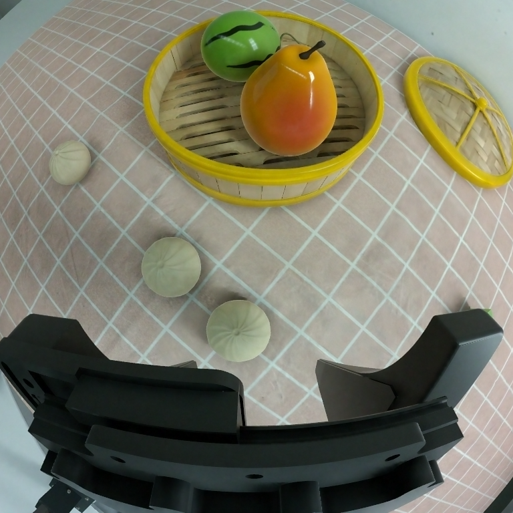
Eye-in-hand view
Can you tell which is nearer the fingertips, the orange toy pear or the yellow rimmed bamboo steamer lid at (431,90)?
The orange toy pear
For the next grasp on the green toy watermelon, shift left or shift right?
Left
Please find the distance between the white bun at (246,329) and the gripper's fingertips. Roughly is fine. Spell it out.
Four centimetres
The gripper must shift which way to line up with the spot at pixel (85,156), left or right?
Left
How far ahead, along the approach direction, is the green toy watermelon from the gripper fingers? Roughly is fine. Spell it out.
Twelve centimetres
What's the remaining forward stroke to the spot at pixel (186,262)? Roughly is fine. Spell it out.
Seven centimetres
Does aligning the hand with the spot at pixel (140,135) involve moving right? Write 1 for yes and 0 for no.
0
